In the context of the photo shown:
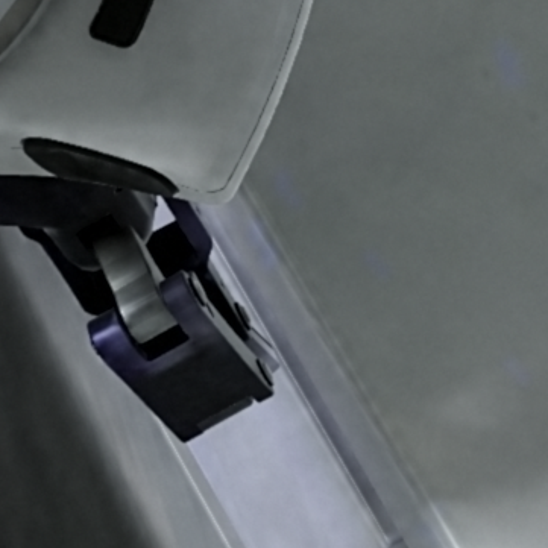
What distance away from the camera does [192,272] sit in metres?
0.797

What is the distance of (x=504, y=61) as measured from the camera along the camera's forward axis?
3.043 ft

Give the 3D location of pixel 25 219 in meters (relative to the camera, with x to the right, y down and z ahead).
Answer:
(-0.056, -0.012, 0.779)

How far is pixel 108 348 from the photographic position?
2.567 feet

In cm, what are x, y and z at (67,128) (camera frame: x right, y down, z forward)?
(-4.2, -2.9, 69.6)

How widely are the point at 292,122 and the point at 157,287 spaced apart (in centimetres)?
14.5

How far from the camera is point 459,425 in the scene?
2.884 ft

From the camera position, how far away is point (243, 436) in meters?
1.028

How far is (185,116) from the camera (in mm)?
696

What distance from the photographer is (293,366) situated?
94.8 cm

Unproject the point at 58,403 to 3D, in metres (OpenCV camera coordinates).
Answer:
(-0.082, 0.049, 1.316)

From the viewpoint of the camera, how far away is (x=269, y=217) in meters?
0.903

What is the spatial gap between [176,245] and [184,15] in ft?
0.448

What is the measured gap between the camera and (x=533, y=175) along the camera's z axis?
2.993ft

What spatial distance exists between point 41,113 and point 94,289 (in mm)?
133

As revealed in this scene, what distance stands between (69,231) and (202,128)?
0.101m
